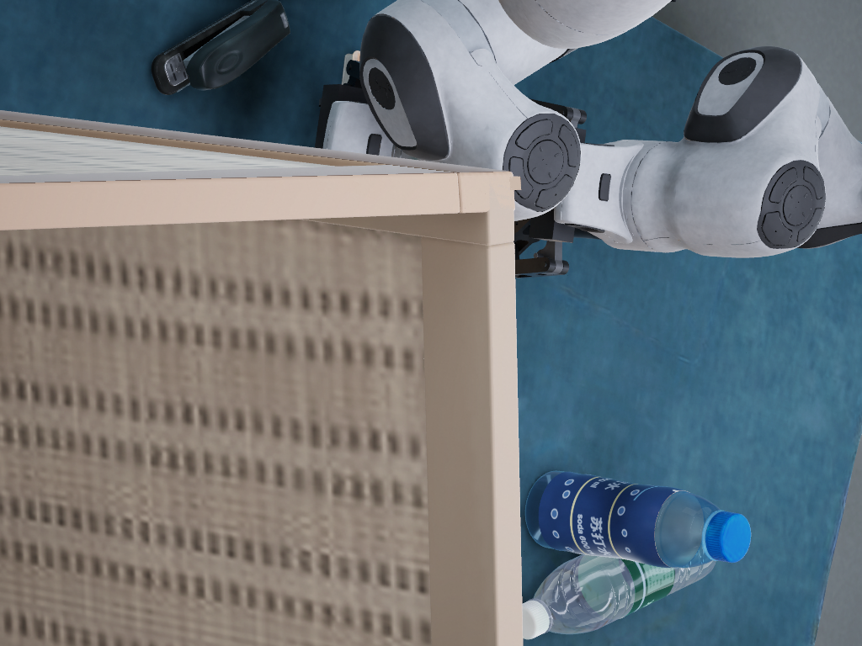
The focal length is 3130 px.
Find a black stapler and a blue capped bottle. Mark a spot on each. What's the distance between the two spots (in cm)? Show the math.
Black stapler: at (179, 62), depth ~ 236.7 cm
Blue capped bottle: at (621, 527), depth ~ 262.2 cm
Difference in the image plane ~ 50.9 cm
Depth difference = 262.2 - 236.7 = 25.5 cm
Straight-line distance = sqrt(difference in the image plane**2 + depth difference**2) = sqrt(50.9**2 + 25.5**2) = 56.9 cm
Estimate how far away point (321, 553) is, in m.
1.24
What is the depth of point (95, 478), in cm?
133.1
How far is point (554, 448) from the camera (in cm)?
272.5
